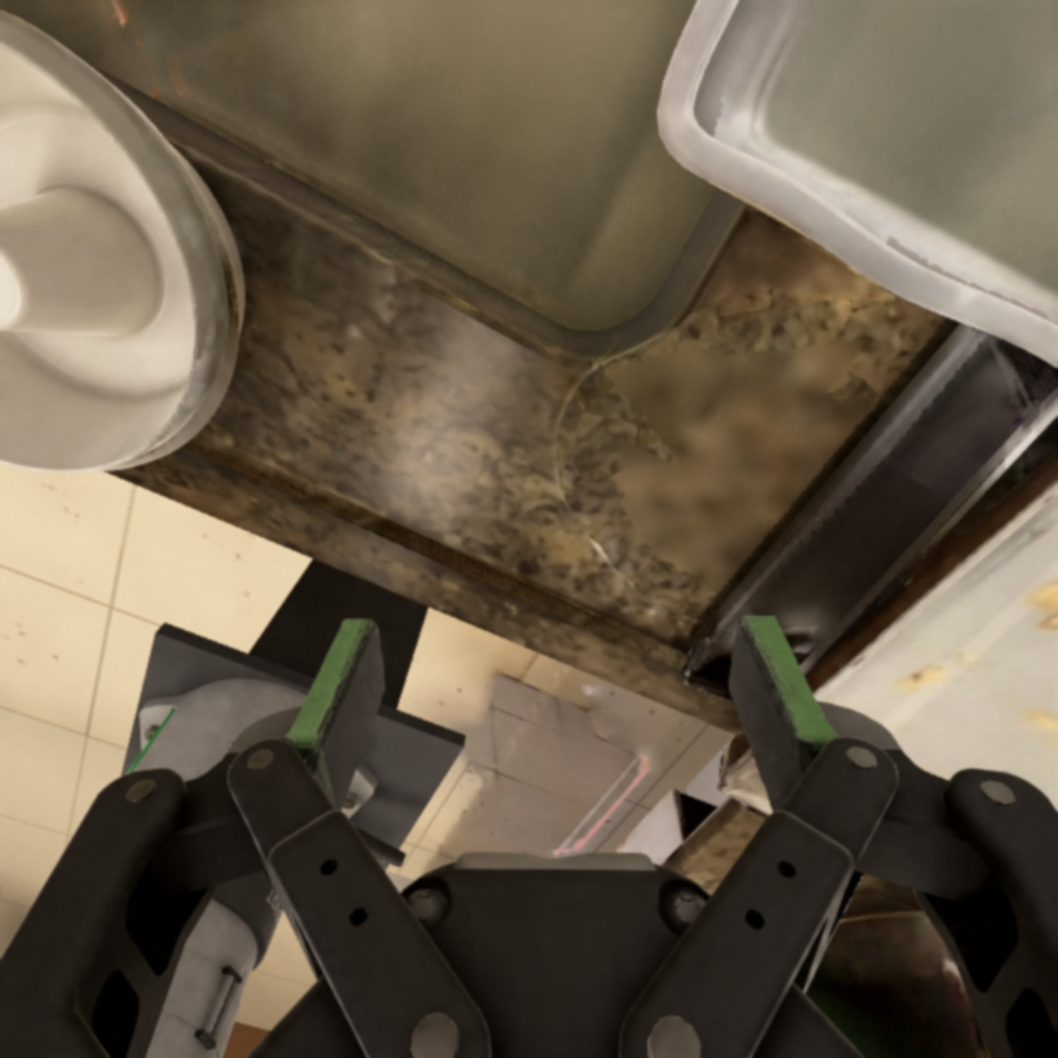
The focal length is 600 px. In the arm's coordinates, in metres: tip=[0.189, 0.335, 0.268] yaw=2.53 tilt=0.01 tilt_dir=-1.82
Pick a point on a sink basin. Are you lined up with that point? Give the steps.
Sink basin: pixel (276, 181)
Going straight down, the gripper lands at: (554, 397)
Gap right in the image ≈ -0.157 m
Gap up in the image ≈ 0.117 m
Image right, in the arm's axes = (cos(yaw), sin(yaw)) = (cos(2.53), sin(2.53)) = (-0.819, 0.574)
Image up, in the arm's axes = (-sin(yaw), cos(yaw)) = (-0.574, -0.819)
Move = gap right · image right + gap up · image up = -0.157 · (-0.819, 0.574) + 0.117 · (-0.574, -0.819) = (0.061, -0.186) m
Target = tip + move = (0.189, 0.335) + (0.061, -0.186) = (0.250, 0.149) m
Length of the move = √(0.061² + (-0.186)²) = 0.196 m
Lined up (within 0.02 m)? 0.196 ≥ 0.02, so no
